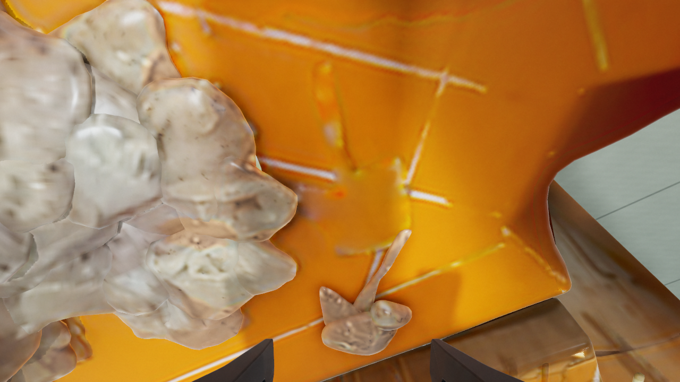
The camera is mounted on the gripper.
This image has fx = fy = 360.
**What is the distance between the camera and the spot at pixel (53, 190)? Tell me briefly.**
Somewhere near 11.8 centimeters.

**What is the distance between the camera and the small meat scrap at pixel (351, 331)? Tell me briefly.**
Somewhere near 17.7 centimeters.

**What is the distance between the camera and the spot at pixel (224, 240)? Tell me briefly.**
Somewhere near 15.0 centimeters.

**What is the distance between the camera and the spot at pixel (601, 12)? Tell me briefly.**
Somewhere near 11.1 centimeters.

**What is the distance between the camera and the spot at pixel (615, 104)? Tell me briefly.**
Somewhere near 12.6 centimeters.

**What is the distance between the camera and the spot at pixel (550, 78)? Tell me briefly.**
Somewhere near 12.2 centimeters.

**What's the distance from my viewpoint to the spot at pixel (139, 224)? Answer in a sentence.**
I'd say 15.0 centimeters.

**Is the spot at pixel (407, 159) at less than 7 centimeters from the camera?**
No

